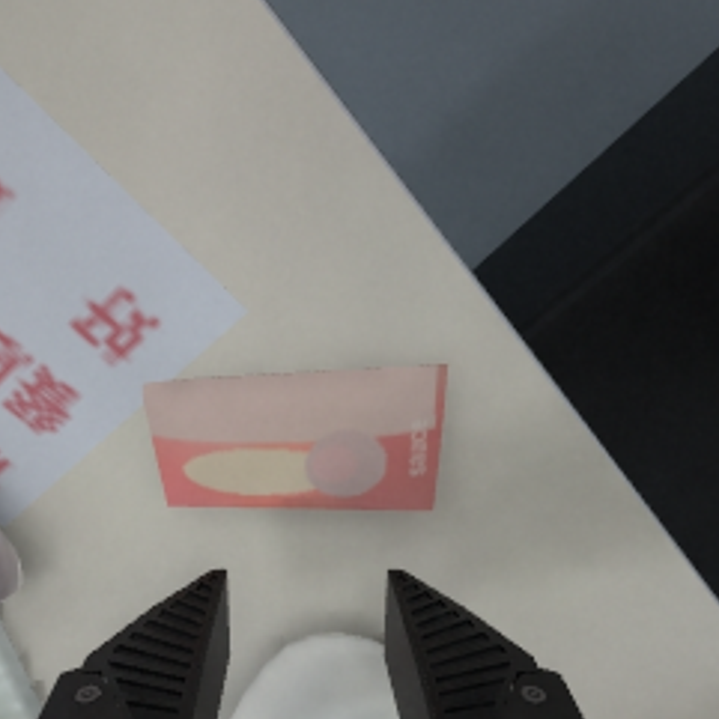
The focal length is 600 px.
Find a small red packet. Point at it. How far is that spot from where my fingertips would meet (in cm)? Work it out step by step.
Where the fingertips would meet: at (307, 610), depth ≈ 16.9 cm
Small red packet: at (380, 454), depth ≈ 16.1 cm
Forward = object depth − fingertip depth = 16.1 − 16.9 = -0.8 cm
Right of the fingertips ≈ 1.9 cm
Down from the fingertips ≈ -4.4 cm
Distance = √(forward² + right² + down²) = √((-0.8)² + 1.9² + (-4.4)²) = 4.9 cm
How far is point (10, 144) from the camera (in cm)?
13.2
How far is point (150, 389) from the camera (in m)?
0.16
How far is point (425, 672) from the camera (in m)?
0.12
